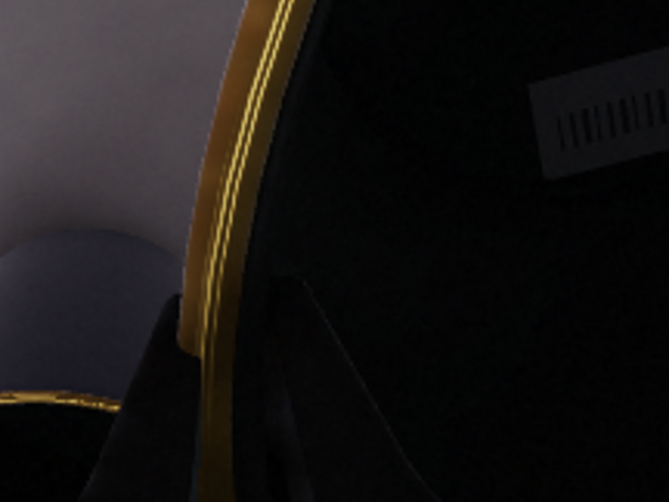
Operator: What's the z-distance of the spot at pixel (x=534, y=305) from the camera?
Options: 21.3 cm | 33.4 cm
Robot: 33.4 cm
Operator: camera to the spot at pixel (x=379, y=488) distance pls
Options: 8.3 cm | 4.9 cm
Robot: 8.3 cm
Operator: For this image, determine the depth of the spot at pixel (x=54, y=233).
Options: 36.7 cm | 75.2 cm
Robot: 75.2 cm
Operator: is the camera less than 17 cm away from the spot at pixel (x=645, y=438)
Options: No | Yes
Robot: No
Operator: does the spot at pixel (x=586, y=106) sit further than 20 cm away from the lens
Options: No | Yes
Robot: Yes
